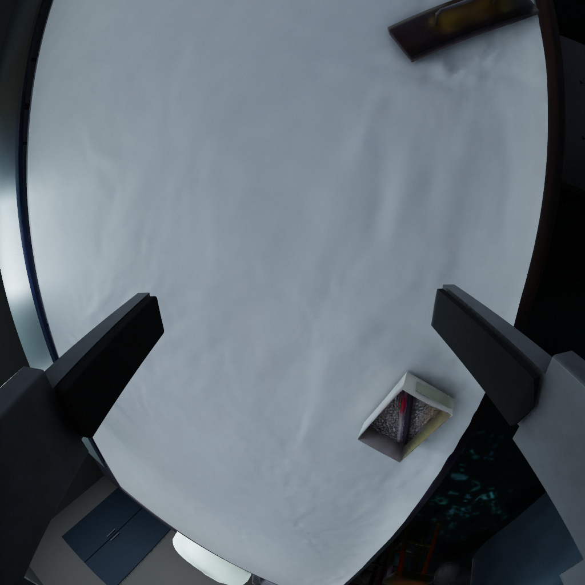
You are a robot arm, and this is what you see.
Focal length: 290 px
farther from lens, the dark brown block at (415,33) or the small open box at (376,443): the small open box
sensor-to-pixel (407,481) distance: 49 cm
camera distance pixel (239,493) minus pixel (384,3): 53 cm
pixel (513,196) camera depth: 29 cm
